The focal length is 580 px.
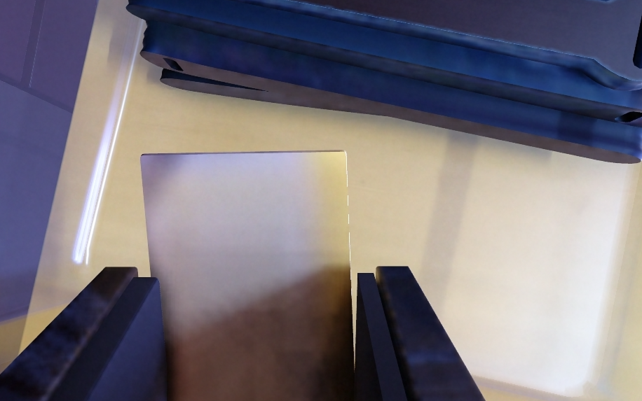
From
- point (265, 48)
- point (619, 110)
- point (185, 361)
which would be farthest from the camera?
point (265, 48)

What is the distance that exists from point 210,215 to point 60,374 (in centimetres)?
3.1

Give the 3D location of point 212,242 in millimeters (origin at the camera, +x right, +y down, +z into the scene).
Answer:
(-14, 6, 77)

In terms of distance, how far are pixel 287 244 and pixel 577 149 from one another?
185mm

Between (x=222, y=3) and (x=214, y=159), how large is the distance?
0.495 ft

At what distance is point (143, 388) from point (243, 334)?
0.051 ft

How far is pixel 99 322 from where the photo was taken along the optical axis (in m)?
0.060

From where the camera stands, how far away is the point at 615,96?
0.662ft

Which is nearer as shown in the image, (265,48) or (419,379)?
(419,379)

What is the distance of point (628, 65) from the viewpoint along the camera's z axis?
190 millimetres

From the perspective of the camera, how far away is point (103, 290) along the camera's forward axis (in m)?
0.066

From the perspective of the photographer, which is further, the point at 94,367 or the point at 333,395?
the point at 333,395

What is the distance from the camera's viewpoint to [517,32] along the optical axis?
193 mm

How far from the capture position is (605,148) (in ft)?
0.723

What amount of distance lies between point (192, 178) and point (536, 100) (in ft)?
0.564

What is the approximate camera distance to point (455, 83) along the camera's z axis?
0.218 meters

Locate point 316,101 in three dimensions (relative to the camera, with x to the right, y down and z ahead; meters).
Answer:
(-0.002, -0.043, 0.253)

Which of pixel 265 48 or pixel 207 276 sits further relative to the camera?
pixel 265 48

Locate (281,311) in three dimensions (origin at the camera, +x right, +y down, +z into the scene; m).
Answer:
(-0.005, 0.015, 0.077)

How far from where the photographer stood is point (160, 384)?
0.073 meters

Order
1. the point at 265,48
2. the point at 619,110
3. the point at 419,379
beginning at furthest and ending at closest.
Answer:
the point at 265,48, the point at 619,110, the point at 419,379

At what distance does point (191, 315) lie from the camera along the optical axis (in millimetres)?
77
